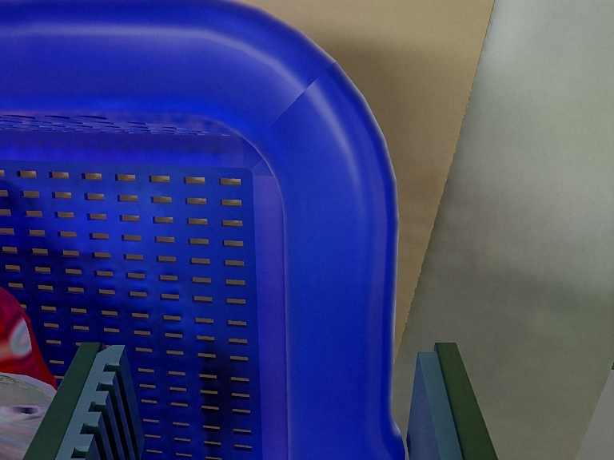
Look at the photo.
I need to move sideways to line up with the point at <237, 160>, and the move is 16 mm left.
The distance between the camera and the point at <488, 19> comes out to 182 mm.
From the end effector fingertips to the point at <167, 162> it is 116 mm.
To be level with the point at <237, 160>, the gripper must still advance 105 mm.
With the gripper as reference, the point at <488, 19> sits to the right.
